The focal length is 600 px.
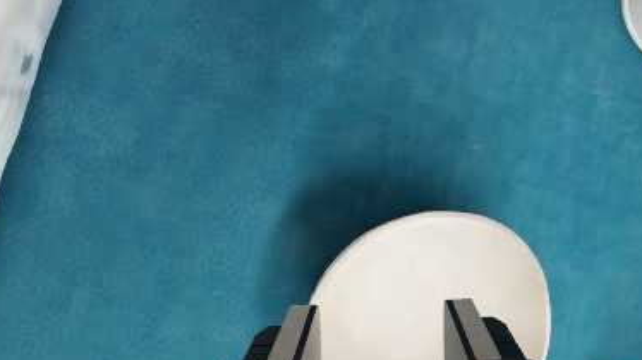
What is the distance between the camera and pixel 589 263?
0.336 metres

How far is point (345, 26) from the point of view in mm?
293

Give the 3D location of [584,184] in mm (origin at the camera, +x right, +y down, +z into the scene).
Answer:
(152, 3, 329)

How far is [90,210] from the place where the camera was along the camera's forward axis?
0.286 metres

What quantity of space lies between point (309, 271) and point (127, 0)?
0.491 feet

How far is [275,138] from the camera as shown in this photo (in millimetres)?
295

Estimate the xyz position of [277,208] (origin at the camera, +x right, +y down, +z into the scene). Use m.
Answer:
(-0.020, 0.013, 0.300)

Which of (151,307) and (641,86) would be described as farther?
(641,86)

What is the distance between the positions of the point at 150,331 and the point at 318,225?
0.090 meters

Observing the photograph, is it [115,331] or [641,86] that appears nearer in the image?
[115,331]

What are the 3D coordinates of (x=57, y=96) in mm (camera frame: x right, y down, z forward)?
(-110, -36, 277)

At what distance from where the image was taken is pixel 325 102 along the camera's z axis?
297 millimetres

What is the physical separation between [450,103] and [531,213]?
0.079 m

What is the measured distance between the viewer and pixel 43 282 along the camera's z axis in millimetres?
287

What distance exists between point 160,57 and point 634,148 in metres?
0.262

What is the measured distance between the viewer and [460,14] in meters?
0.302

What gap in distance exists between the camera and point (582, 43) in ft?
1.039

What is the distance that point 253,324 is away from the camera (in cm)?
30.6

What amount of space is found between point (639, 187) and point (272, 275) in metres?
0.218

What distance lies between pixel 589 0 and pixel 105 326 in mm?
296
